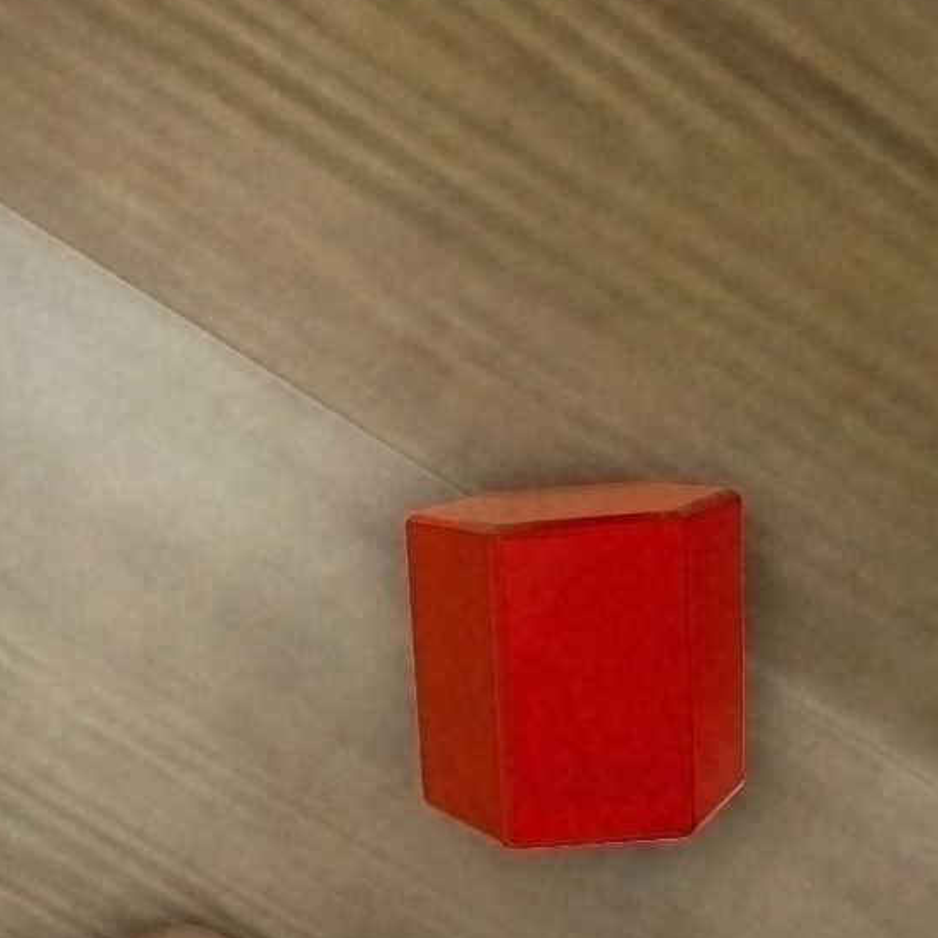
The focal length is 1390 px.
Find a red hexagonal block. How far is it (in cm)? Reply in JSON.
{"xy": [572, 740], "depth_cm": 16.4}
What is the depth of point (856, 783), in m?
0.205
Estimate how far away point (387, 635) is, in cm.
20.1
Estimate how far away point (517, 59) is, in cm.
18.3
